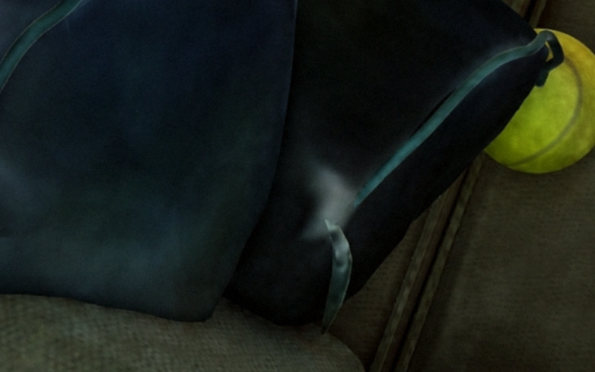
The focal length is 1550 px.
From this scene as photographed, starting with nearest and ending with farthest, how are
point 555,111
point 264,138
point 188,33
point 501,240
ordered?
point 188,33
point 264,138
point 555,111
point 501,240

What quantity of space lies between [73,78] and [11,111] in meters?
0.02

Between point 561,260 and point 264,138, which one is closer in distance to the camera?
point 264,138

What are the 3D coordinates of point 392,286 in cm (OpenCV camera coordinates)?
(4.3, 4.6, 70.7)

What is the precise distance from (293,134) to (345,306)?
16.5cm

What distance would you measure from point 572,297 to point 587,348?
0.02 meters

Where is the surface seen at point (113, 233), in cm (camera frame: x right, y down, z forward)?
(-5.8, 1.5, 49.3)

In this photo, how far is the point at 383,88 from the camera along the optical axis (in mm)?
560

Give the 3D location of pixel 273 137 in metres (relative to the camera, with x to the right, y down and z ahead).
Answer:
(-0.008, -0.017, 0.548)

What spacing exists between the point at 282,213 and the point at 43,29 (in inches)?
5.53

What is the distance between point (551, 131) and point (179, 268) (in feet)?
0.72

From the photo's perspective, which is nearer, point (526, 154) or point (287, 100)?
point (287, 100)

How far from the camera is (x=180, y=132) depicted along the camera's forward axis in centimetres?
50.1

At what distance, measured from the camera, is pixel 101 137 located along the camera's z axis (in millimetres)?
479

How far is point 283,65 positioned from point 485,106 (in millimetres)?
106

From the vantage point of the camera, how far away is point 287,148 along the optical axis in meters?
0.56

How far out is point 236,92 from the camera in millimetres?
514

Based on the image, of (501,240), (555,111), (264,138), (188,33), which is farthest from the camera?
(501,240)

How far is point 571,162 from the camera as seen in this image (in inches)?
27.24

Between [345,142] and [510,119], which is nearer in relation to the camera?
[345,142]

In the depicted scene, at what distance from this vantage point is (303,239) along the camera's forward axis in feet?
1.84

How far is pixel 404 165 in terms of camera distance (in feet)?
1.87

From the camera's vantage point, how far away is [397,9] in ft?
1.90
